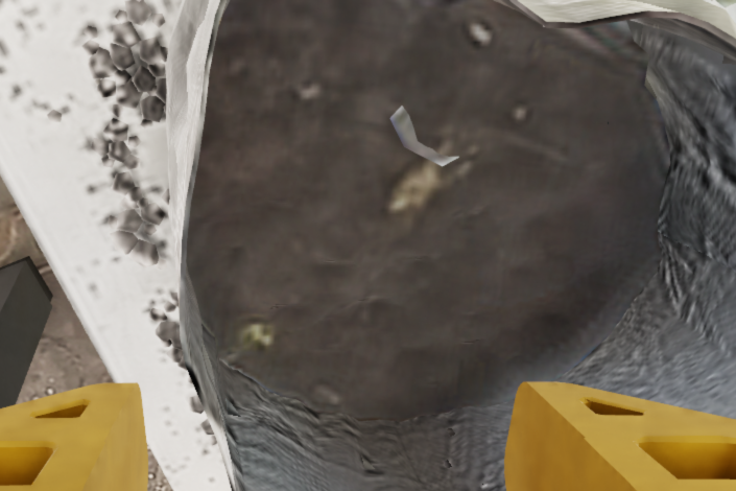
Is the surface at (706, 77) on the left or right of the gripper as seen in the photo?
I'd say right.
Project the fingertip-to-surface at (706, 77) vector onto the approach axis: how long is it?
Close to 77 millimeters.
Question for the scene: gripper goes 50 millimeters ahead in its facing direction — is the surface at (312, 295) still beyond it?
Yes
